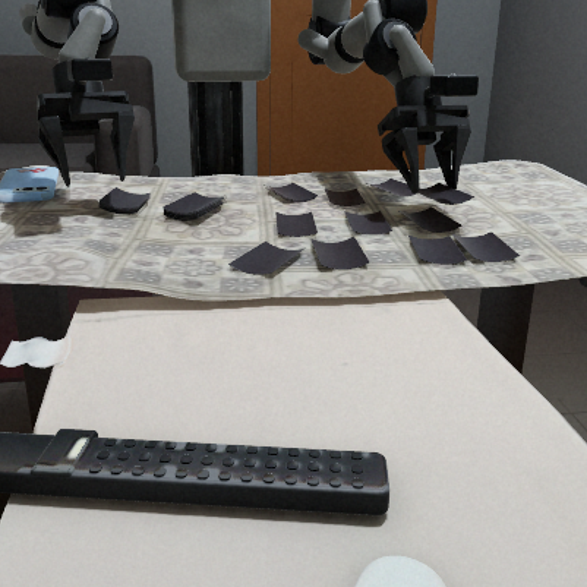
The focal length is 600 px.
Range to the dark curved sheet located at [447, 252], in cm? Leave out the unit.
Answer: 65.1
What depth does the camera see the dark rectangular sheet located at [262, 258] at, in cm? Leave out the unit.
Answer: 63.3
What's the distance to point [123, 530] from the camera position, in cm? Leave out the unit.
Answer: 31.1
